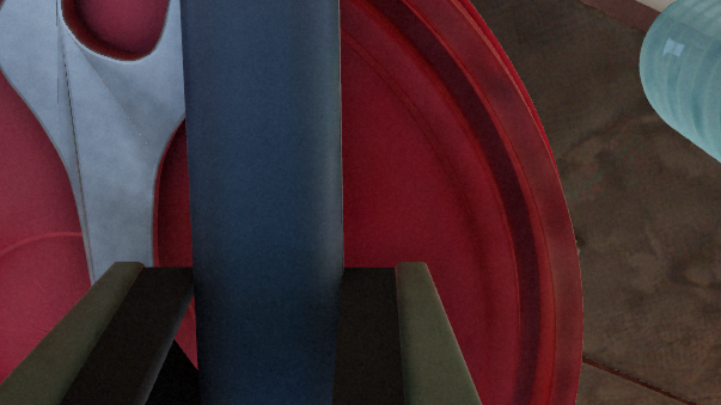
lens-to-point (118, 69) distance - 142 mm
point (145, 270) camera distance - 121 mm
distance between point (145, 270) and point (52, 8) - 49 mm
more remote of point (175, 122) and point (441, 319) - point (175, 122)
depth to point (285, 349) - 122 mm
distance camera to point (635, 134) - 351 mm
